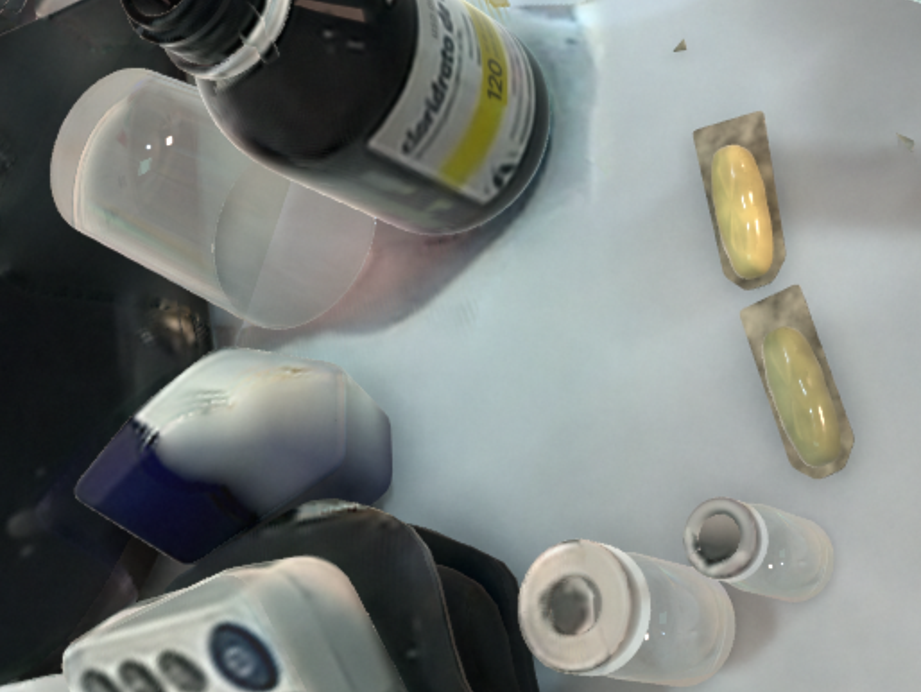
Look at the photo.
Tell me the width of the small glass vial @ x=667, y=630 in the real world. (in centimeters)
2.3
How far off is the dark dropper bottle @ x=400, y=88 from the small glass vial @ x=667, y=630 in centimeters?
11.5
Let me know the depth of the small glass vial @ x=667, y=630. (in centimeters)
33.2
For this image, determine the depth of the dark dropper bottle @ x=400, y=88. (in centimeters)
36.1
